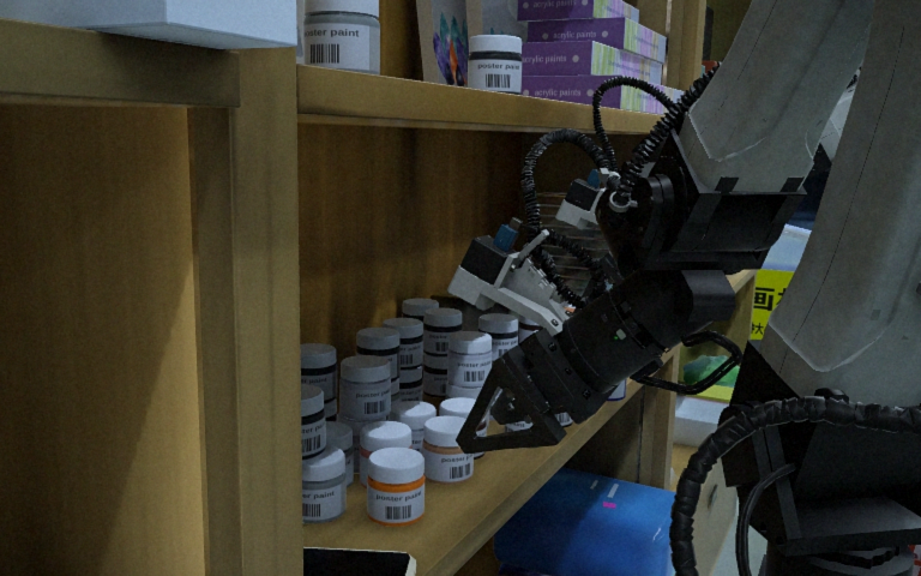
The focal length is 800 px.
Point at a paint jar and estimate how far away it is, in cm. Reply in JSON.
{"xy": [353, 406], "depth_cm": 74.5}
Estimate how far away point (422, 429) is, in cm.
77.4
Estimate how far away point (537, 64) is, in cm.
99.8
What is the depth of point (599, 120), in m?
0.826
